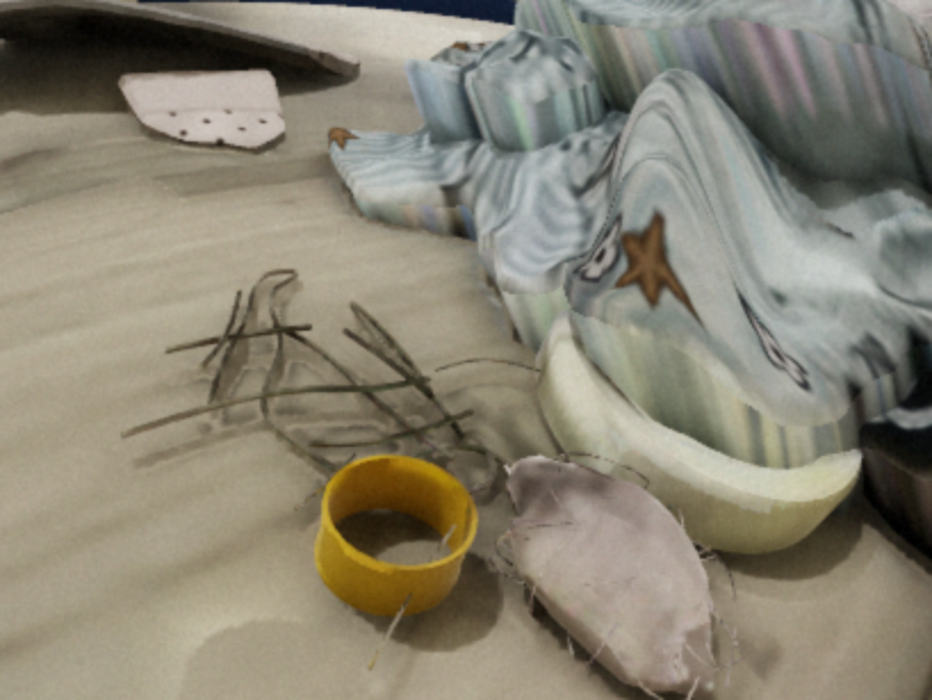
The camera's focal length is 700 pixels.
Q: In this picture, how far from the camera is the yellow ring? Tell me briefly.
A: Roughly 76 mm from the viewpoint.
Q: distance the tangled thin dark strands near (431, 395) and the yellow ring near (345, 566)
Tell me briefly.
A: Somewhere around 37 mm.
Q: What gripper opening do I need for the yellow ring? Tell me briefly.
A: About 17 mm, judging by the image.
